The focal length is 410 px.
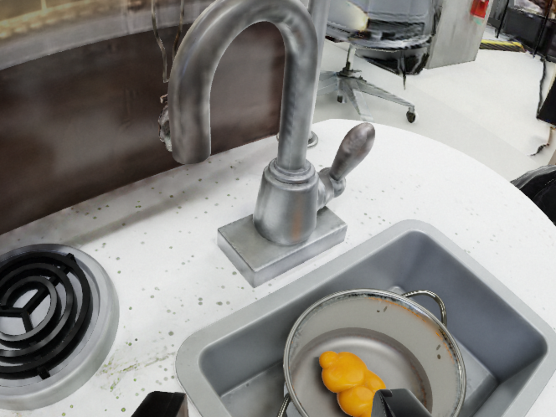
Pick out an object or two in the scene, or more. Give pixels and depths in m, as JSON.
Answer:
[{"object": "tap spout", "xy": [193, 60], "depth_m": 0.160}, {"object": "tap lever", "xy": [363, 132], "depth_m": 0.265}]

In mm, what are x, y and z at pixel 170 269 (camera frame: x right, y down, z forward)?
(-79, 44, 289)

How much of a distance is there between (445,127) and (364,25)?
0.756 meters

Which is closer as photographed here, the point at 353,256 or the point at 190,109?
the point at 190,109

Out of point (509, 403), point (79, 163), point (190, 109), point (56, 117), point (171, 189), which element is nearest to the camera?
point (190, 109)

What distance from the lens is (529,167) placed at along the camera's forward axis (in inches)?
63.50

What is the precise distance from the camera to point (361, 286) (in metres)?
0.334

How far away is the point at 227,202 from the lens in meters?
0.351

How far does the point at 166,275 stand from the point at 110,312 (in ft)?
0.176

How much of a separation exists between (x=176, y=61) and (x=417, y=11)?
1.386m

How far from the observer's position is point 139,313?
25.7 centimetres

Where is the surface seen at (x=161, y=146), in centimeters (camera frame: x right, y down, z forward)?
(-10.7, -5.7, 35.8)

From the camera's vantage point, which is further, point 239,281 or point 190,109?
point 239,281

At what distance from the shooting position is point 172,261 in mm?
295

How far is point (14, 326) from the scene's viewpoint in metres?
0.227

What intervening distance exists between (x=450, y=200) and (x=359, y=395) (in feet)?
0.725

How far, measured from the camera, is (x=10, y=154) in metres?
0.265

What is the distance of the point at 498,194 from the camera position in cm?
40.6
